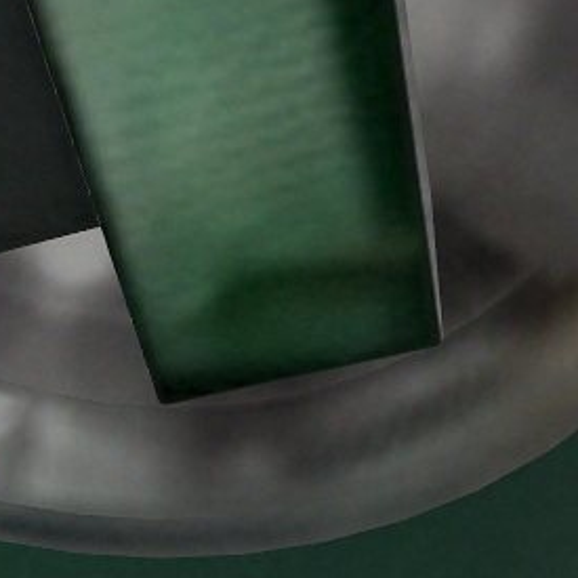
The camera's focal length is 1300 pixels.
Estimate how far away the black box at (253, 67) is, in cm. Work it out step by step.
True size ≈ 4.6 cm
Edge pixels: (61, 109), (409, 33)
Size in the image = √((409 - 61)² + (109 - 33)²) = 356 px
Depth = focal length × true size / size in the image = 1300 × 4.6 / 356 = 16.8 cm
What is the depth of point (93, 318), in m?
0.241
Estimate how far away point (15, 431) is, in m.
0.233
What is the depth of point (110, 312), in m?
0.240
